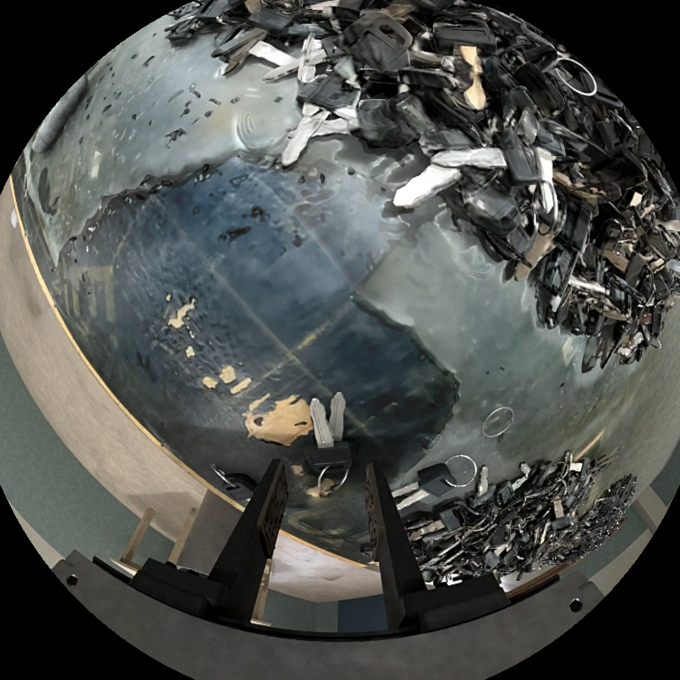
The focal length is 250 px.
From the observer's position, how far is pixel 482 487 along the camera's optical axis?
15.9 cm

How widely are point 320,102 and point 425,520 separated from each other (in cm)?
27.0

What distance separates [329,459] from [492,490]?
151 mm

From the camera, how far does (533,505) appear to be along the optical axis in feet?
0.53

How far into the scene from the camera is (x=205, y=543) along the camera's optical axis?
0.955ft

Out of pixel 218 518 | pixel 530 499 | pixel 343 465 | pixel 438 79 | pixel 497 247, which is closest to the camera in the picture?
pixel 438 79

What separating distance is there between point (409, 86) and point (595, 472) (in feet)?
1.35

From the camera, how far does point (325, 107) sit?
0.07 metres

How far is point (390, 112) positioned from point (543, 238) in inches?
3.43

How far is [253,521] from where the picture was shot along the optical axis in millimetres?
72

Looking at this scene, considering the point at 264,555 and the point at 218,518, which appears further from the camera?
the point at 218,518

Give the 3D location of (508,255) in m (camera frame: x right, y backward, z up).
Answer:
(0.076, -0.093, 0.038)

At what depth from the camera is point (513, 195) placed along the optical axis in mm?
91

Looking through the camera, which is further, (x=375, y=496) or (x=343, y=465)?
(x=343, y=465)

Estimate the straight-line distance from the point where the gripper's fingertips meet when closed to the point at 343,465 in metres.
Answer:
0.02

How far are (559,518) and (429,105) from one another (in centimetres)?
34.9

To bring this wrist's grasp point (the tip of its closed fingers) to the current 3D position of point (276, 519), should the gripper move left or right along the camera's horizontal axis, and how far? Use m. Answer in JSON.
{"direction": "left", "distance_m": 0.021}

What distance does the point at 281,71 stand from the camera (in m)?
0.07

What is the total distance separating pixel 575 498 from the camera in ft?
0.51

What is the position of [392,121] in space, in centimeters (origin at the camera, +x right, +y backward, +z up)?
(2.0, -7.1, 8.4)

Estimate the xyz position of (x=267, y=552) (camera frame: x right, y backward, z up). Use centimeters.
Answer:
(-2.9, -7.3, -8.4)

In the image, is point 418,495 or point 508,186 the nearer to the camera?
point 508,186

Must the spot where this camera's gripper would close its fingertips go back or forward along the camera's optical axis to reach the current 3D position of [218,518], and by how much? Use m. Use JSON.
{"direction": "forward", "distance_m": 0.227}

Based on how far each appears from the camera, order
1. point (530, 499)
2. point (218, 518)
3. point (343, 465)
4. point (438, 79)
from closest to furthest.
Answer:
point (438, 79) < point (343, 465) < point (530, 499) < point (218, 518)

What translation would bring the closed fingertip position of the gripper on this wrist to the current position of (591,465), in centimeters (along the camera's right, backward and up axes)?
(29.5, -4.5, -7.0)

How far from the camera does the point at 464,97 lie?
2.45 inches

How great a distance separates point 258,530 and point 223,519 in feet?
1.36
